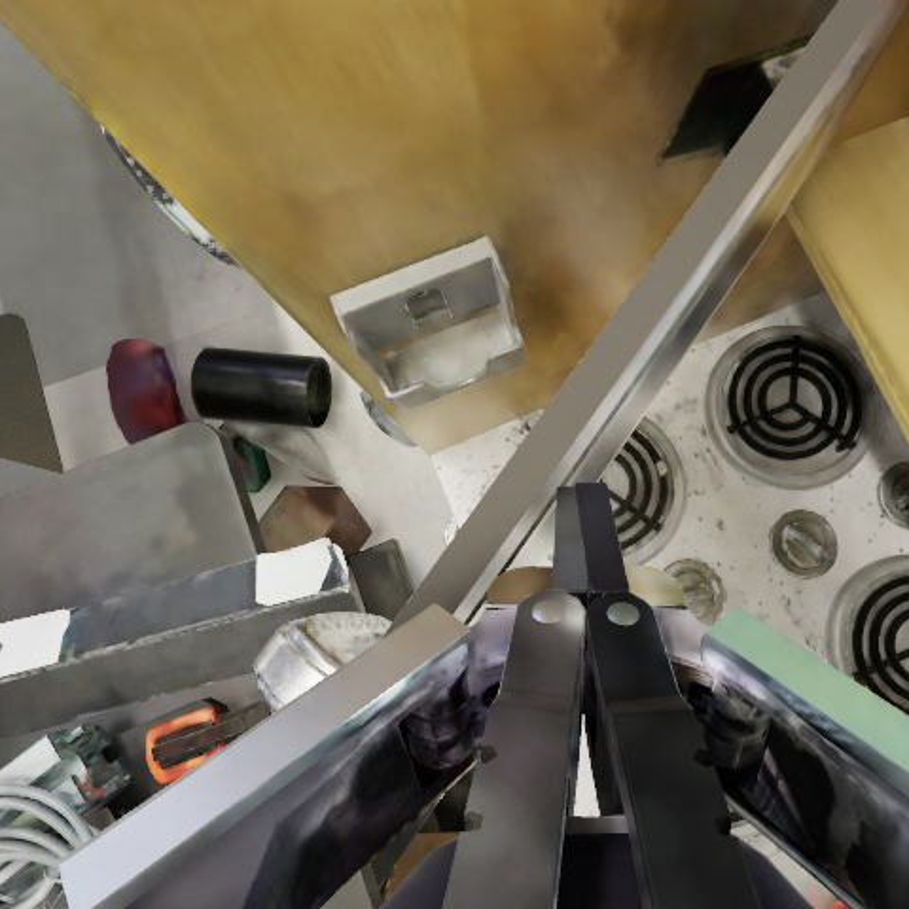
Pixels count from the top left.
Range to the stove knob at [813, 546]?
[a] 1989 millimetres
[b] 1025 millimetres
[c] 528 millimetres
c
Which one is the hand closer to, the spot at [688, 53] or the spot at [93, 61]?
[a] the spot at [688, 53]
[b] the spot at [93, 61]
b
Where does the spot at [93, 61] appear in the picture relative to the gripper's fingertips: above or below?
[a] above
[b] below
a
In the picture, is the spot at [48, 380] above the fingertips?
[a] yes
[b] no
a
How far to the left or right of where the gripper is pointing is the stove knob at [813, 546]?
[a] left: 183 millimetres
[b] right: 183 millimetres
b
